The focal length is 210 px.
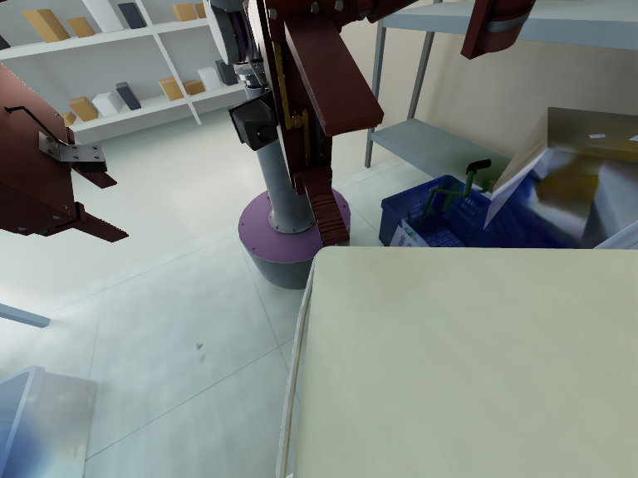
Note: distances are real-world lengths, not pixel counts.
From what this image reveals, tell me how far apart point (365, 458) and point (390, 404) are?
2.0 centimetres

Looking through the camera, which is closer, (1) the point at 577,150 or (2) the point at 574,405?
(2) the point at 574,405

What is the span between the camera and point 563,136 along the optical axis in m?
0.647

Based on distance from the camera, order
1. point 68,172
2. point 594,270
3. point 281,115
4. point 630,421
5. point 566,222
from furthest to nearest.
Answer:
point 566,222 → point 68,172 → point 281,115 → point 594,270 → point 630,421

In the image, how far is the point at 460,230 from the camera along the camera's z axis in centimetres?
116.3

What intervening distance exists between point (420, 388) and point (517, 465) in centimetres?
3.3

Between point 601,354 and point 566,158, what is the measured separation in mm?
847

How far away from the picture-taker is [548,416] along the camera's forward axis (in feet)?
0.253

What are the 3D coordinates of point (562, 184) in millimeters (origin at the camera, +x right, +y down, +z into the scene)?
(764, -170, 651)

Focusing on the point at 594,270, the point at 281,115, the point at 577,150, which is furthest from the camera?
the point at 577,150

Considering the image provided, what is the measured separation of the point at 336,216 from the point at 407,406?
12.6cm

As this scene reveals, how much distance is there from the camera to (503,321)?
9.7cm

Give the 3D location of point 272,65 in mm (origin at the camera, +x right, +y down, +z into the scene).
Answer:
(-29, -106, 127)

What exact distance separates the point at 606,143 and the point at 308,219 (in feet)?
3.197

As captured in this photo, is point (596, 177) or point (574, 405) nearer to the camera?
point (574, 405)

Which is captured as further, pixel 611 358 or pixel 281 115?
pixel 281 115

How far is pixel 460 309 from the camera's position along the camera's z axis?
102 millimetres

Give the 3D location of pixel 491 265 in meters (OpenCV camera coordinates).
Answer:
(0.095, 0.014, 0.114)

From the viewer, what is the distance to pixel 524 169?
2.386ft

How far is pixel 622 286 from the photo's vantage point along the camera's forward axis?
102 millimetres

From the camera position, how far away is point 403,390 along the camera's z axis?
0.086 metres

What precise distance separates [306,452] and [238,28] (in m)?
0.710

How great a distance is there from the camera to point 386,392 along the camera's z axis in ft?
0.281
